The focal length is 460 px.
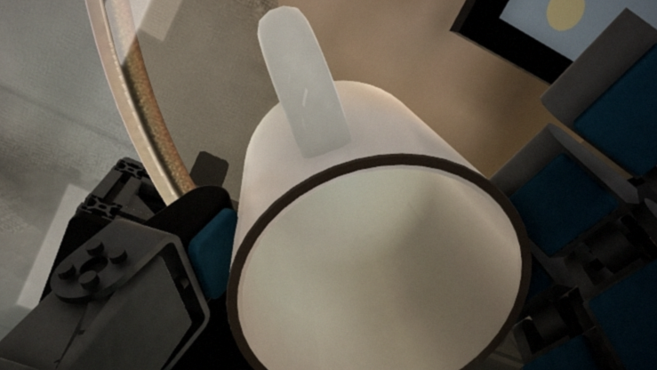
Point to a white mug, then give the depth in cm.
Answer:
(328, 267), 19.0 cm

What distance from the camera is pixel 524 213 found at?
0.12 metres

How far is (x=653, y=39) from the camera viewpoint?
88 mm

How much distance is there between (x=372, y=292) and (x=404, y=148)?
8.5cm

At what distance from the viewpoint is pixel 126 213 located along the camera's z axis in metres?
0.39

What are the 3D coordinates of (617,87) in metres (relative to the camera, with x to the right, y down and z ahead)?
(0.059, -0.020, 0.092)

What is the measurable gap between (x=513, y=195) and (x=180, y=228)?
0.296 ft

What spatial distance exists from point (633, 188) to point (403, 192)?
0.310 feet

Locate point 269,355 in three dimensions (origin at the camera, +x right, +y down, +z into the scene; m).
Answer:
(-0.016, 0.047, 0.125)

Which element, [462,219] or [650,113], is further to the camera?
[462,219]

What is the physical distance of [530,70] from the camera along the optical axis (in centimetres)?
23.7

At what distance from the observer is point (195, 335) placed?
12.9 cm

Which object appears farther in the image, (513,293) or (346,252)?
(346,252)

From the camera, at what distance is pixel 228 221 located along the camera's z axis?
0.13m

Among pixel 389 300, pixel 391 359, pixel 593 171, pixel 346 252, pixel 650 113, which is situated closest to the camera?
pixel 650 113

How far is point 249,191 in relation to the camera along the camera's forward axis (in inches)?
5.11

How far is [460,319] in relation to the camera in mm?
141

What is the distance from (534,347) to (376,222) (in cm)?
8.5
